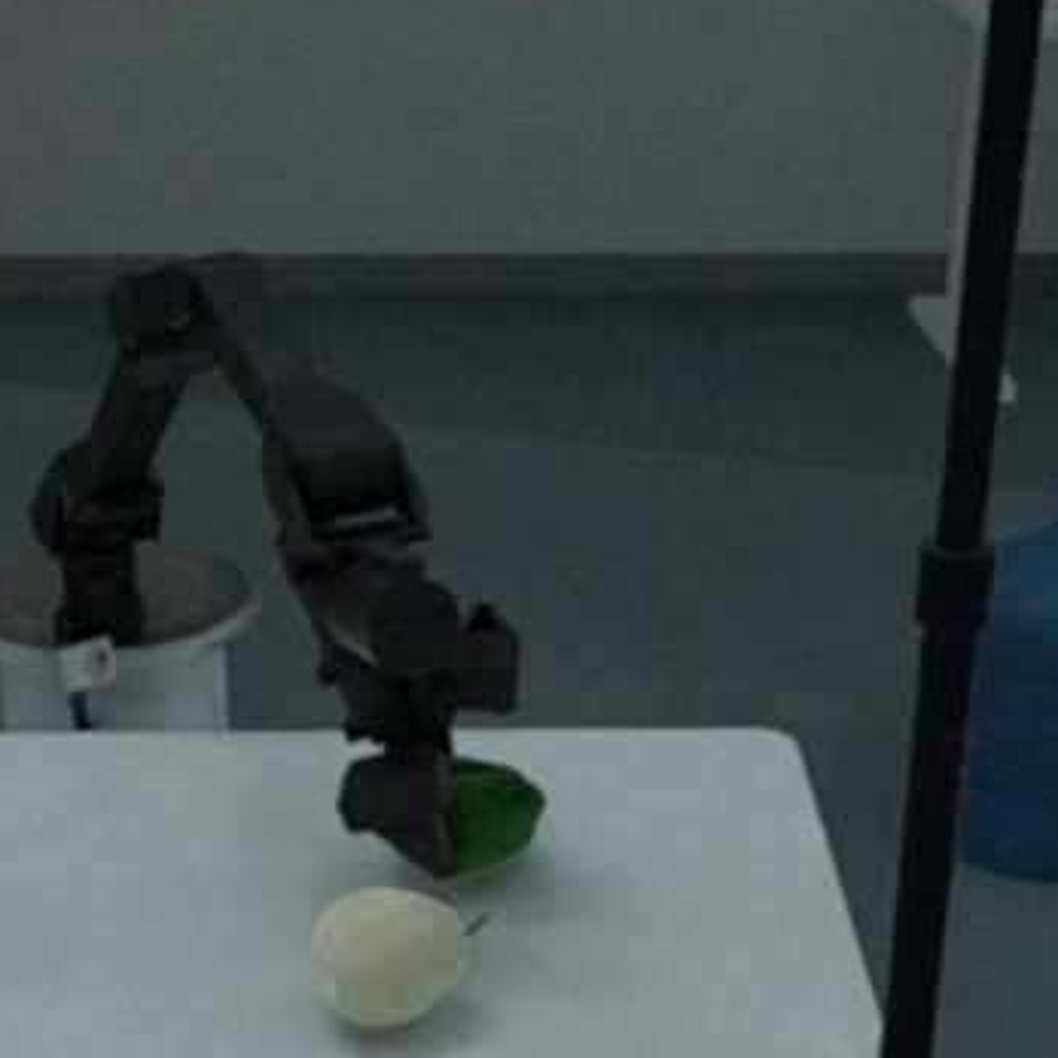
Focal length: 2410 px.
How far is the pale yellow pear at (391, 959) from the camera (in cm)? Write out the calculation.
Physical size ≈ 8.0 cm
Edges: (314, 935), (453, 979)
Size in the image = √((453 − 314)² + (979 − 935)²) = 146 px
Distance from the camera = focal length × physical size / size in the image = 2410 × 8.0 / 146 = 132.1 cm
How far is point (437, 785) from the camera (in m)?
1.373
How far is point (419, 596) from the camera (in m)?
1.316
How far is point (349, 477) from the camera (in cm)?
135.0
